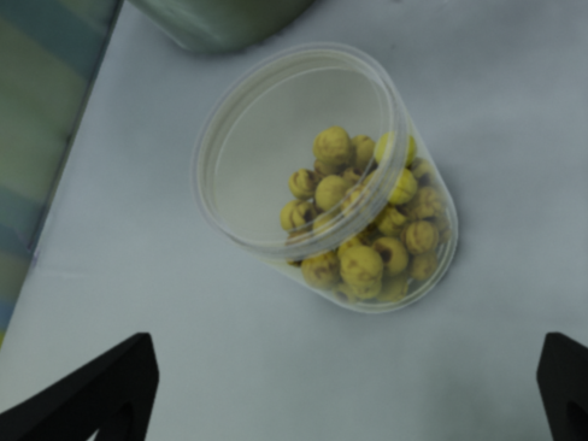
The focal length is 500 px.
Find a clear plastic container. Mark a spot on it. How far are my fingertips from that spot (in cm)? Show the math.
Where the fingertips would meet: at (348, 353), depth ~ 11.5 cm
Clear plastic container: at (311, 134), depth ~ 20.3 cm
Ahead = object depth - fingertip depth = 20.3 - 11.5 = 8.8 cm
Right of the fingertips ~ -1.4 cm
Down from the fingertips ~ -6.5 cm
Total distance = sqrt(ahead**2 + right**2 + down**2) = sqrt(8.8**2 + (-1.4)**2 + (-6.5)**2) = 11.0 cm
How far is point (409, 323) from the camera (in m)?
0.28
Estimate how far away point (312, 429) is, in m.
0.28
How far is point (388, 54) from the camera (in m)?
0.36
